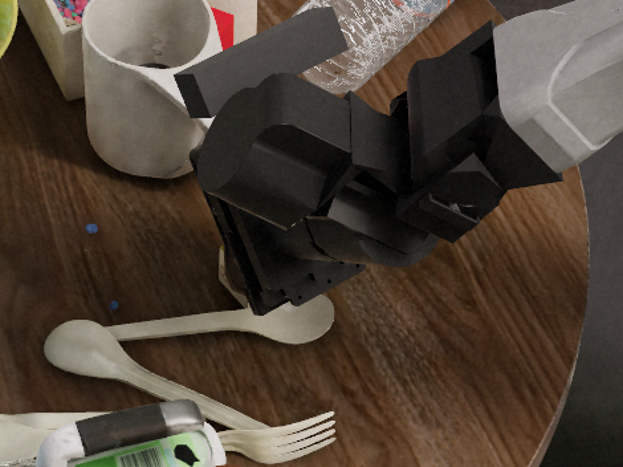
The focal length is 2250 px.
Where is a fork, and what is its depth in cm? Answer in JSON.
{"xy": [248, 446], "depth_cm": 125.6}
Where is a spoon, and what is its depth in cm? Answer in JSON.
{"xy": [81, 350], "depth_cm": 129.3}
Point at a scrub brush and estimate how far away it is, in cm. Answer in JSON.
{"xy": [65, 466], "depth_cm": 119.7}
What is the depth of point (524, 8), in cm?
242.1
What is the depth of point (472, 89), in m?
1.09
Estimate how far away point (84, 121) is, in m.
1.43
